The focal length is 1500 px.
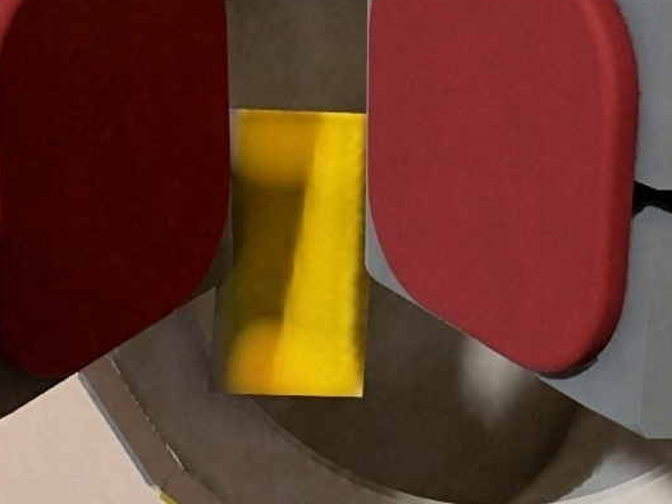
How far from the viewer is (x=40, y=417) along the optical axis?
0.309 metres

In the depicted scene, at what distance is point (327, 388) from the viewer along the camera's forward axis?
0.141 m

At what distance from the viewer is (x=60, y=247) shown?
0.107 meters

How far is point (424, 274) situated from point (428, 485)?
180 mm

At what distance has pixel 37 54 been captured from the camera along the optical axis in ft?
0.331

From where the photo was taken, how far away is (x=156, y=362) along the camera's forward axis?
169mm

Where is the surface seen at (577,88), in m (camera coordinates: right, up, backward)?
(0.016, 0.011, -0.101)

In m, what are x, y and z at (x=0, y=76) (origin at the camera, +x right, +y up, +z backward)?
(-0.022, 0.012, -0.098)

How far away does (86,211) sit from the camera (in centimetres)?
10.9

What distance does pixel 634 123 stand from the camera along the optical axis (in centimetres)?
10.0

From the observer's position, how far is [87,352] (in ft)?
0.368

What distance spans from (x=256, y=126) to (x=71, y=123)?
0.037 m

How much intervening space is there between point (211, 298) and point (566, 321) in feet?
0.560

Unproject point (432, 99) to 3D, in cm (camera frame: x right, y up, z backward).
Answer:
(0.7, 1.2, -11.7)

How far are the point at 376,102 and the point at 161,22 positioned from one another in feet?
0.066

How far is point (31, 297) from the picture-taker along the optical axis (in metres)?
0.105
